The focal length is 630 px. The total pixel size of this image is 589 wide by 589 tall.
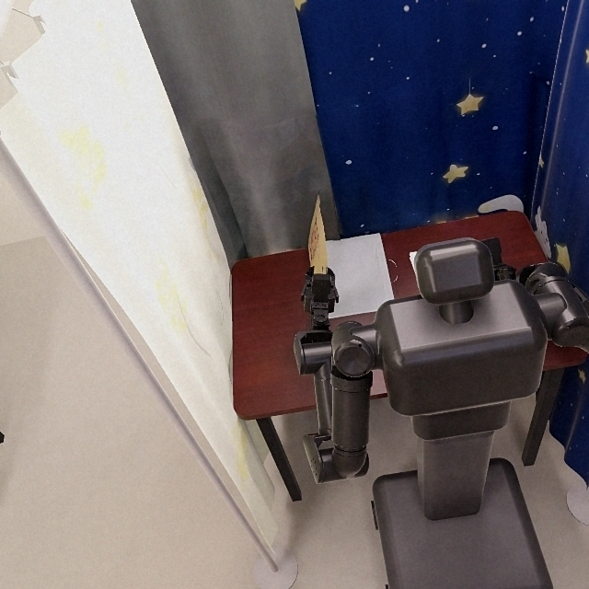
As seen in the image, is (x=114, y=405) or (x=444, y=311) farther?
(x=114, y=405)

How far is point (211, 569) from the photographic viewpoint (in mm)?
2250

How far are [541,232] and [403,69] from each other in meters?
0.660

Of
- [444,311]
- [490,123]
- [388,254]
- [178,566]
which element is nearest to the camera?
[444,311]

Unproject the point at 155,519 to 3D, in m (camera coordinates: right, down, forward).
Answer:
(-0.532, 0.859, 2.399)

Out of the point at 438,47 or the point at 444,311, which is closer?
the point at 444,311

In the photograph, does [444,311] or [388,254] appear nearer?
[444,311]

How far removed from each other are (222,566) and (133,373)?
3.201ft

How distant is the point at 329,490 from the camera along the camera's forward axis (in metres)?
2.357

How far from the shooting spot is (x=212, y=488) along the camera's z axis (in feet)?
8.006

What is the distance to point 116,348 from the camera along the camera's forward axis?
2.949m

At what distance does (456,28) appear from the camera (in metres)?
1.581

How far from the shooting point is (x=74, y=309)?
10.326 ft

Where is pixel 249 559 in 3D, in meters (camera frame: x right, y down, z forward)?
(-0.160, 0.947, 2.250)

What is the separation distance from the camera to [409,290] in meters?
1.949

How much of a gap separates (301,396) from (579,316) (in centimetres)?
78.8

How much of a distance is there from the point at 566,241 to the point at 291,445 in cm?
131.1

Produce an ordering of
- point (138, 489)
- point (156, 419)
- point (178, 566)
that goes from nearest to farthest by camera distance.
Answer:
point (178, 566) < point (138, 489) < point (156, 419)

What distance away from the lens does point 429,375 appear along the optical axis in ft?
4.210

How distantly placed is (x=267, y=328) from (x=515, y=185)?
0.908 meters

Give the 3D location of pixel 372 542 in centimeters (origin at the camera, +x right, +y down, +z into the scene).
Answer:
(27.4, 87.4, 221.7)

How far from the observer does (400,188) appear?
6.475 ft

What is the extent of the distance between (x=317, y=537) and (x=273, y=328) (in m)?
0.843
